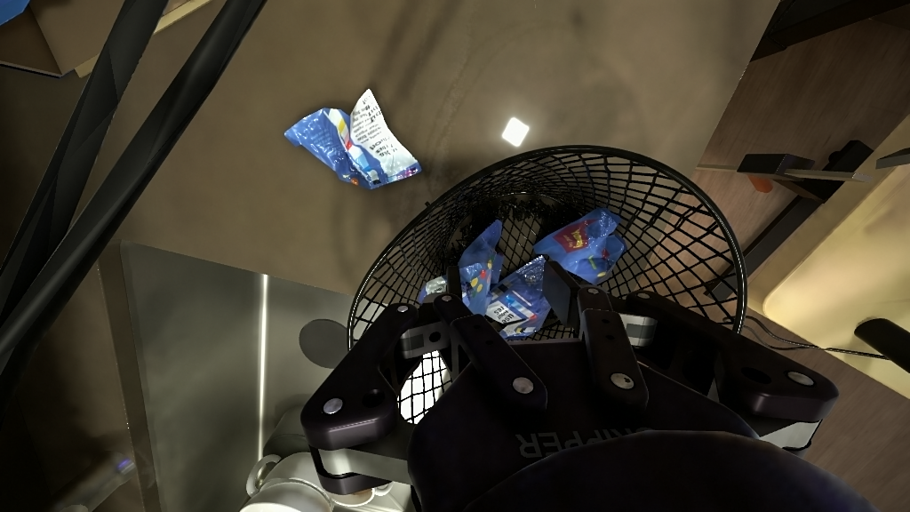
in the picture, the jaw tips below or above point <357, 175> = Below.
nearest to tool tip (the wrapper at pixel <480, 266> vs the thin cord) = The wrapper.
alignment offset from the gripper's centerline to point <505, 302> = Right by 1 inch, down by 2 inches.
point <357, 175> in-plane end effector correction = Left by 4 inches, up by 2 inches.
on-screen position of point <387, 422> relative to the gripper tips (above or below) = Below.
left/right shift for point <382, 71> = Left by 3 inches.
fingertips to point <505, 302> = 3 inches.
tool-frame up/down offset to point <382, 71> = Up by 5 inches.
